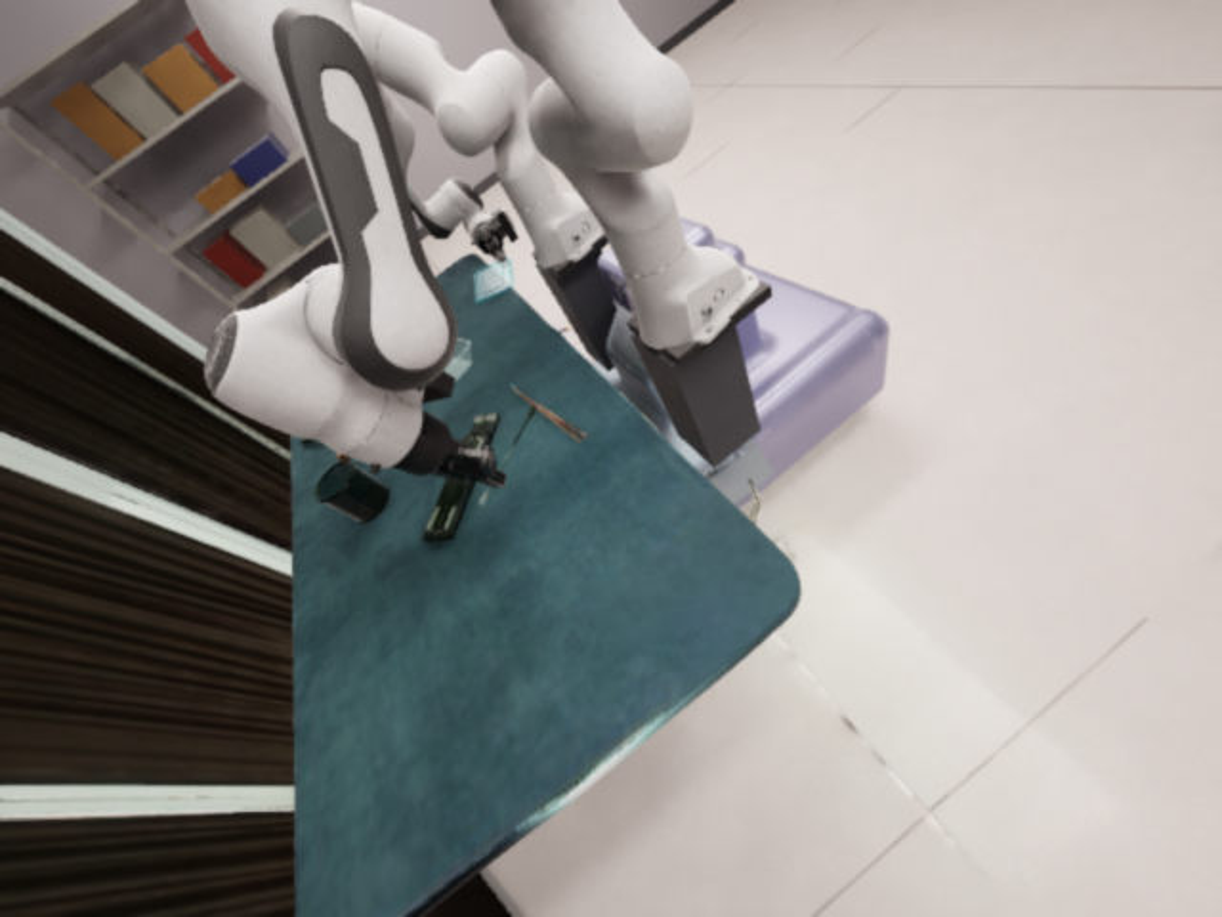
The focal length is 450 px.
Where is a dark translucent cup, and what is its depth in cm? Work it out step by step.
Pixel: (342, 480)
Endpoints: (323, 473), (381, 512)
Size in pixels = √((381 − 323)² + (512 − 473)²) = 70 px
Physical size ≈ 13.0 cm
Distance = focal length × physical size ÷ size in pixels = 450 × 13.0 ÷ 70 = 83.6 cm
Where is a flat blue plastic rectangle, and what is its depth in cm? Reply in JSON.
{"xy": [491, 287], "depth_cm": 120.2}
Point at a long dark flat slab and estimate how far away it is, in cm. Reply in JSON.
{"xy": [447, 520], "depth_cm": 76.8}
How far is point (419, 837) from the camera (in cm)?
51.9
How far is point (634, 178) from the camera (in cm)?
63.3
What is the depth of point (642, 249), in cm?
65.2
